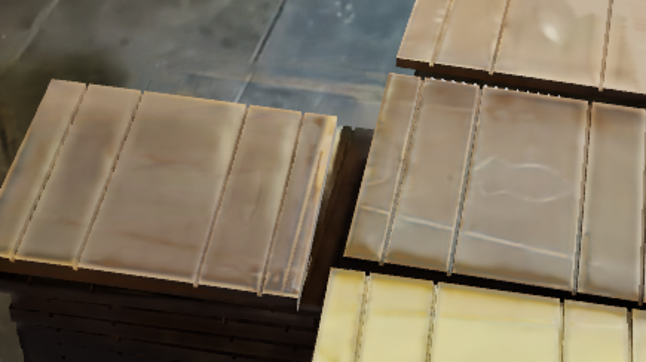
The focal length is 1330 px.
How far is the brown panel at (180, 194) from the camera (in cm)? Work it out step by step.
True size ~ 13.7 cm
Edge pixels: (9, 171), (317, 214)
Size in the image = sqrt((317 - 9)**2 + (214 - 171)**2) = 311 px
Distance = focal length * true size / size in the image = 1330 * 13.7 / 311 = 58.6 cm
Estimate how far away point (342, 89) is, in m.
1.215
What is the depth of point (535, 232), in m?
0.548
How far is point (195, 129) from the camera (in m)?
0.611
